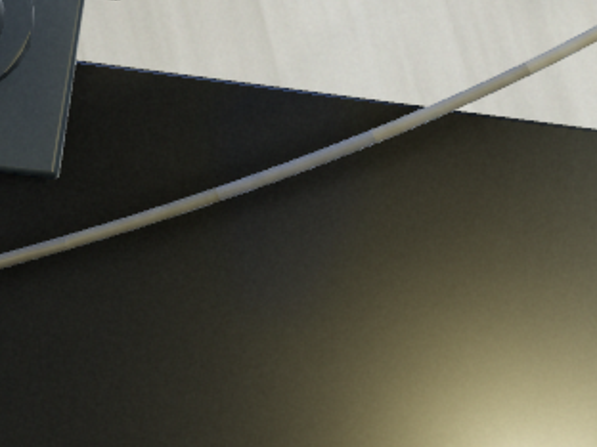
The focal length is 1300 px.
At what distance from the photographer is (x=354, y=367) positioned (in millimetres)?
386

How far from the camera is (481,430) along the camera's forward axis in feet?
1.26

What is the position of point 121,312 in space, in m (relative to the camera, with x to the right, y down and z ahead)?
(-0.053, 0.027, 0.387)

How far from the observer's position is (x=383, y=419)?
0.38 meters

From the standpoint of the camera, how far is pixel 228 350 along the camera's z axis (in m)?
0.39

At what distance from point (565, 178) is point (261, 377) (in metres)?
0.11

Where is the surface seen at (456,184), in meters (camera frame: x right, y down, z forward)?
(0.048, -0.012, 0.397)

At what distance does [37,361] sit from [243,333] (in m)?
0.06

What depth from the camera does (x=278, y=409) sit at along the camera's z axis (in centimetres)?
38.4

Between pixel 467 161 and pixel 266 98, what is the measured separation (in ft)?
0.21

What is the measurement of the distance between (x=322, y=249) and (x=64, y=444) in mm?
96

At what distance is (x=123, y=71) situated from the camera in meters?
0.40

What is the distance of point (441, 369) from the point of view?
387 mm

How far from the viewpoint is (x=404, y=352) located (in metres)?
0.39

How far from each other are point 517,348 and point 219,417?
0.299 ft

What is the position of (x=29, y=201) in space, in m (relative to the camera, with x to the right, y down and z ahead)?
(-0.081, -0.007, 0.391)

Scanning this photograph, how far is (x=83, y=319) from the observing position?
0.39 meters

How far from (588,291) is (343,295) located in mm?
74
